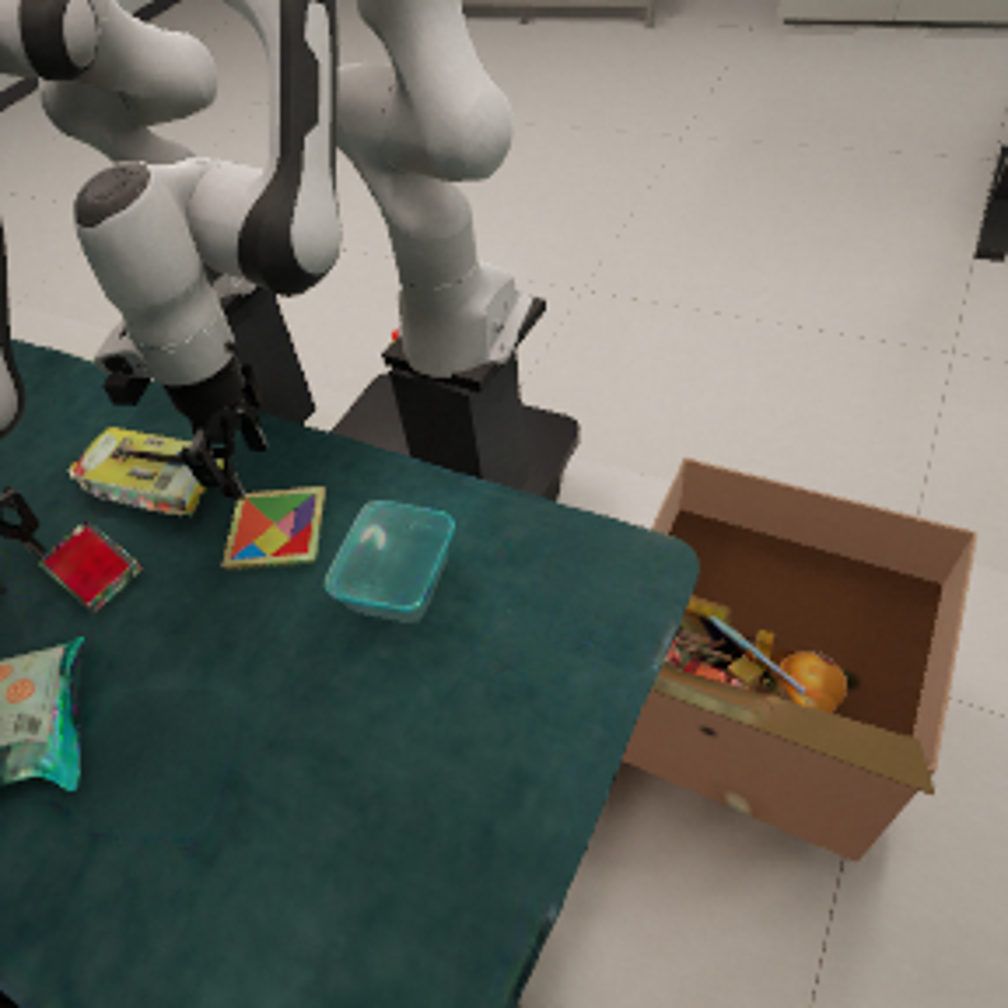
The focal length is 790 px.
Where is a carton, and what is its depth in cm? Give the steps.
Position in the image: (845, 649)
Endpoints: (753, 818), (833, 497)
Size in pixels = sqrt((833 - 753)**2 + (818 - 497)**2) = 331 px
Real size ~ 57.1 cm
Depth = focal length * real size / size in pixels = 790 * 57.1 / 331 = 136.3 cm
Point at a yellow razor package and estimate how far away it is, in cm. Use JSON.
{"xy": [131, 460], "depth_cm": 108.1}
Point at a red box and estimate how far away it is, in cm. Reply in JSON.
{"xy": [78, 565], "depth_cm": 100.4}
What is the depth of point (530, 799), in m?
0.739
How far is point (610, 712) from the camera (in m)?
0.781
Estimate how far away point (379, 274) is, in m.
2.684
